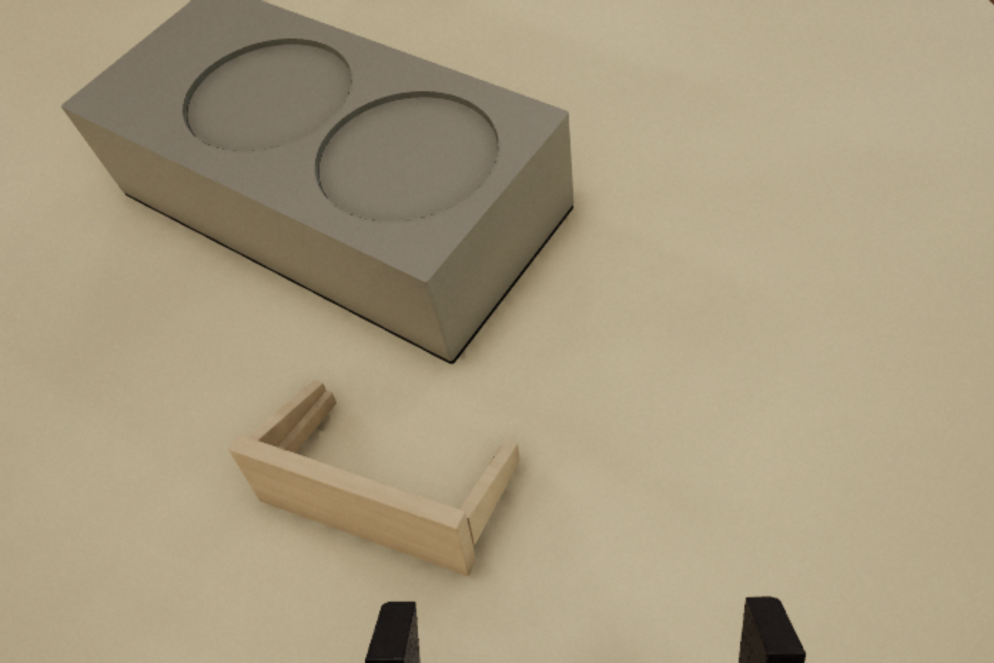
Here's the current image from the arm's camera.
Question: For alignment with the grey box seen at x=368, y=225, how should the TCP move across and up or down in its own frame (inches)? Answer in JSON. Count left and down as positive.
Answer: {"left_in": 3.3, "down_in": -1.6}

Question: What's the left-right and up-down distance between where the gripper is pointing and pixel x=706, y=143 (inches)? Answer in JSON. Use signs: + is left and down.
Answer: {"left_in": -3.6, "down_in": -2.4}

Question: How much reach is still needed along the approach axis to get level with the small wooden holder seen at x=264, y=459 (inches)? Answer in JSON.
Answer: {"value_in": 5.7}

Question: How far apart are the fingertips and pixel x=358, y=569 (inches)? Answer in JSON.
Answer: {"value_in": 7.4}

